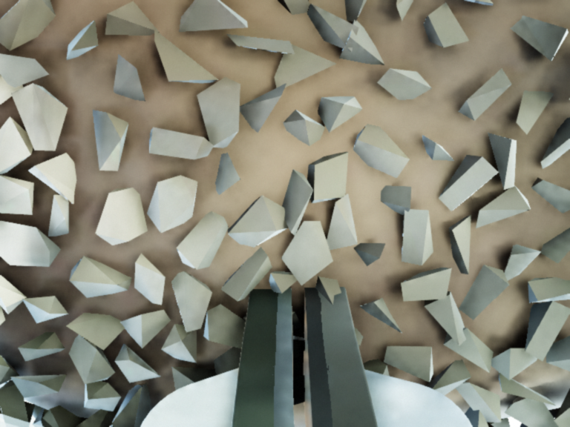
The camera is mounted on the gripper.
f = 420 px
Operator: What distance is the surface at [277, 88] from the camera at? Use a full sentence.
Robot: The distance between the lens and the surface at [277, 88] is 2.4 inches.
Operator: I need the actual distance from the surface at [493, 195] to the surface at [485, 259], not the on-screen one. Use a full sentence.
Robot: The 3D distance between the surface at [493, 195] and the surface at [485, 259] comes to 0.4 inches.
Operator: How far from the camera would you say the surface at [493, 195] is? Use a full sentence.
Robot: Relative to the camera, the surface at [493, 195] sits at a depth of 2.7 inches.
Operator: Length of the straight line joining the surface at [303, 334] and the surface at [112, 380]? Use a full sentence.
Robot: Measured point to point, the surface at [303, 334] and the surface at [112, 380] are 1.5 inches apart.
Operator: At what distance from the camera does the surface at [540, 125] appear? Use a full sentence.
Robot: The z-distance from the camera to the surface at [540, 125] is 2.6 inches.
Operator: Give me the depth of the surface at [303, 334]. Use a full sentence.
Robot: The surface at [303, 334] appears at a camera distance of 2.9 inches.
